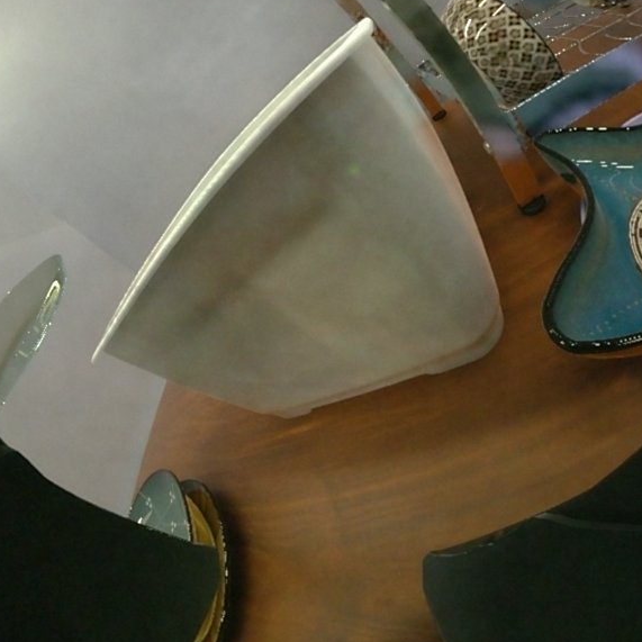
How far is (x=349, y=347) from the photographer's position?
17.5 cm

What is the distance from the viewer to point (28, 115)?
0.41 m

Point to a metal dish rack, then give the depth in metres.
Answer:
(518,128), 0.159 metres

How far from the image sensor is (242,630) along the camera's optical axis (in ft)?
0.61

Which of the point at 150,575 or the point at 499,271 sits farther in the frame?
the point at 499,271

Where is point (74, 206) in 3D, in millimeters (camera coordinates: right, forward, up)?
(-551, 584, 251)

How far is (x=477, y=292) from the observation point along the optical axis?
146 mm

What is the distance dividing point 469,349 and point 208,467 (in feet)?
1.03

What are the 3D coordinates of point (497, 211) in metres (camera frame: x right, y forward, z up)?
(0.138, 0.231, 0.085)

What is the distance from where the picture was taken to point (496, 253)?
21.4 centimetres

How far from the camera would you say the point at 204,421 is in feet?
1.38

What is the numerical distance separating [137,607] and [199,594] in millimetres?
28

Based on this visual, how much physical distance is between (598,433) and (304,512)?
0.20 m

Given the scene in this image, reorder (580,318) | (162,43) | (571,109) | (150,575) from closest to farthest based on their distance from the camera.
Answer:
(150,575)
(580,318)
(571,109)
(162,43)

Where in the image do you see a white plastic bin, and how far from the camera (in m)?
(354, 303), 0.144 m

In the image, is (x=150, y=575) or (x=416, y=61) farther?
(x=416, y=61)

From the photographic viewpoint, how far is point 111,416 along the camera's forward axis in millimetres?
570

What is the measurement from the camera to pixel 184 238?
0.12 m

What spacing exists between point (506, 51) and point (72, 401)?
77.9 cm
